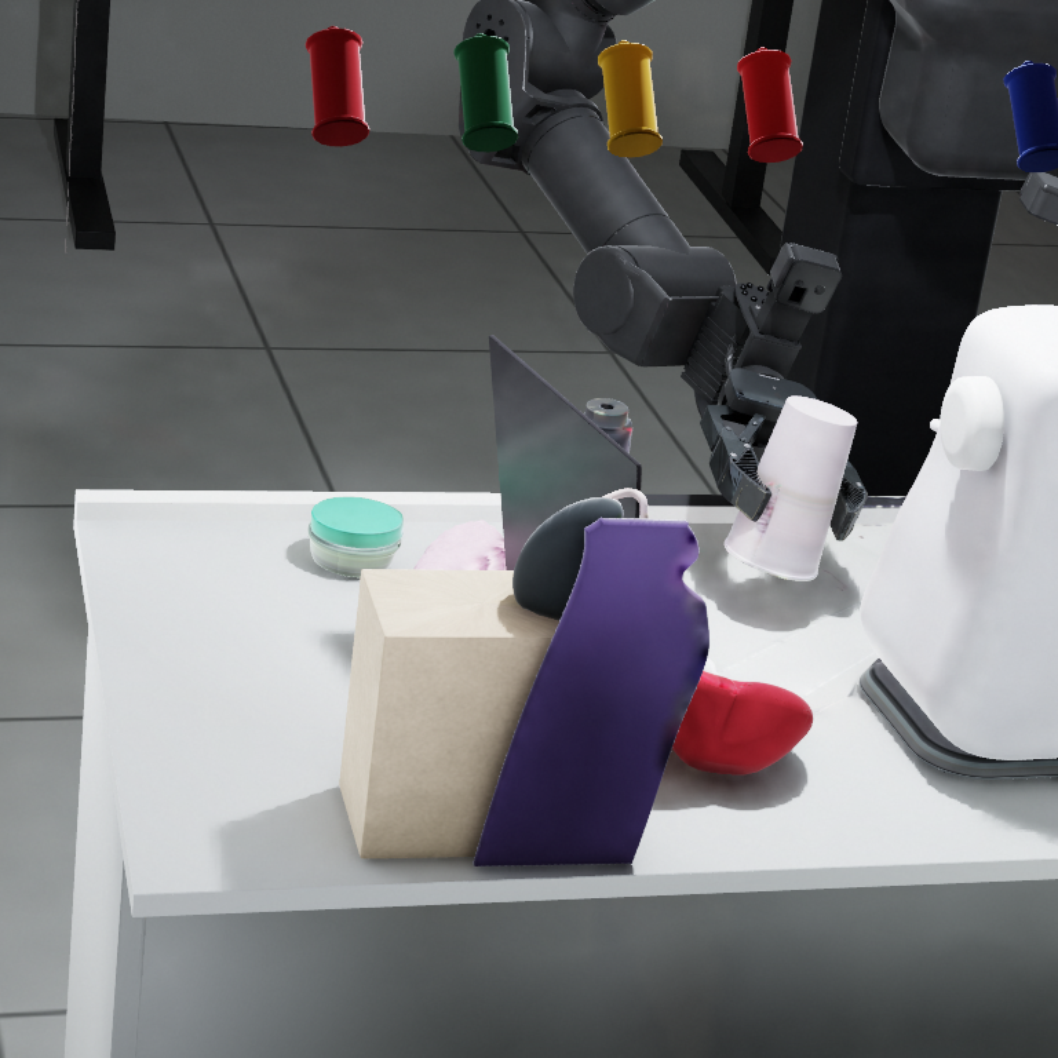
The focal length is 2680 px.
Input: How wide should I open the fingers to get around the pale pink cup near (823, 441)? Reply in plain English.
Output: 0.06m wide.
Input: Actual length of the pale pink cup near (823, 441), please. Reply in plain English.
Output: 0.13m, roughly.
